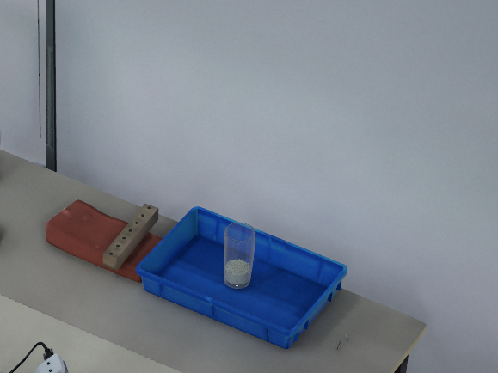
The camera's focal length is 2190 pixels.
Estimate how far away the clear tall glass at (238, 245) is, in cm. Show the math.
True span ≈ 13.6 cm
Edges: (237, 288), (240, 222)
Apparent span = √((240 − 237)² + (288 − 222)²) = 66 px
Depth = focal length × true span / apparent span = 2190 × 13.6 / 66 = 451.3 cm
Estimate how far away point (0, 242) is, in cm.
450.4
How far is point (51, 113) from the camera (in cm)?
483.4
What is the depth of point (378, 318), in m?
4.381
